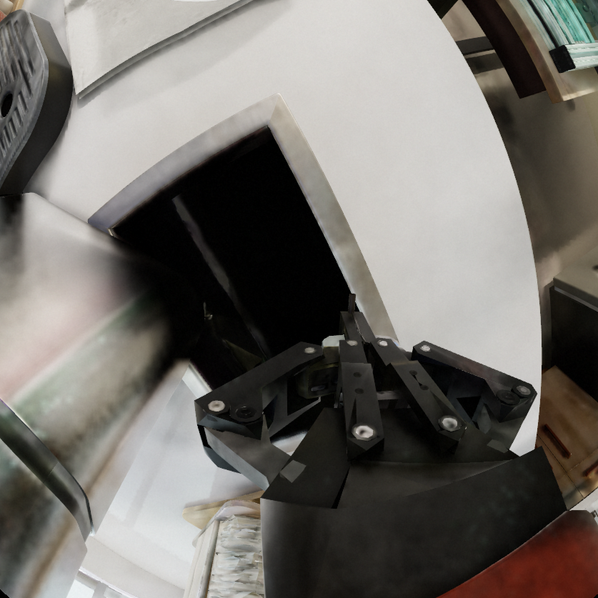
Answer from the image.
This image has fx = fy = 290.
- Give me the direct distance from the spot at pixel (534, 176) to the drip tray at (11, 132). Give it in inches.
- Approx. 62.4 inches
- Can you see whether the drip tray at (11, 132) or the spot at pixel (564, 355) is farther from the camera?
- The spot at pixel (564, 355)
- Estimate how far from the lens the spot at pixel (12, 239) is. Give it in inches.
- Approx. 4.7 inches
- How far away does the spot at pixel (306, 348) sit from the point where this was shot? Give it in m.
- Approx. 0.119 meters
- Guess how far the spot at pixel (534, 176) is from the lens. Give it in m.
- Approx. 0.935 meters
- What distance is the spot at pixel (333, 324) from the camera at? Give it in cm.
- Approx. 55.6 centimeters
